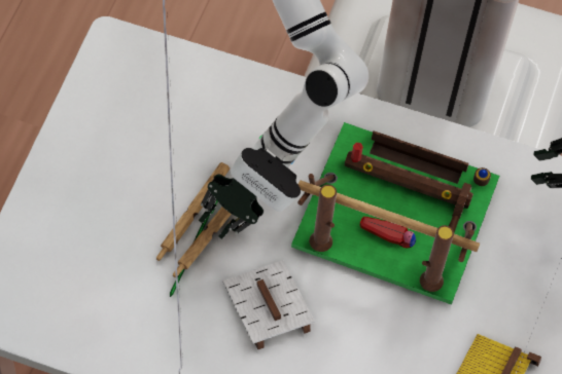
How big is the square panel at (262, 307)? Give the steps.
Actual size ≈ 9.6 cm
Edges: (240, 318), (298, 290)
Size in the image = √((298 − 240)² + (318 − 290)²) = 64 px
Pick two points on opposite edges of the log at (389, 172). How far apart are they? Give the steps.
Actual size ≈ 17.8 cm
Edges: (346, 157), (459, 197)
Size in the image = √((459 − 346)² + (197 − 157)²) = 120 px
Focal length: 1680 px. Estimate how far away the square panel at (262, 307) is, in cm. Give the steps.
Depth = focal length × actual size / size in the image = 1680 × 9.6 / 64 = 252.0 cm
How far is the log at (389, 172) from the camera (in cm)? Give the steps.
Depth = focal length × actual size / size in the image = 1680 × 17.8 / 120 = 249.2 cm
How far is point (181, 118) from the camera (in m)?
2.61
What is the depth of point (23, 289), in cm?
247.8
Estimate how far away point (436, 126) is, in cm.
260.0
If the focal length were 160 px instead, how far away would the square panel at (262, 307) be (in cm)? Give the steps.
Depth = focal length × actual size / size in the image = 160 × 9.6 / 64 = 24.0 cm
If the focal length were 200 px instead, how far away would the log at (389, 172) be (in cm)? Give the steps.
Depth = focal length × actual size / size in the image = 200 × 17.8 / 120 = 29.7 cm
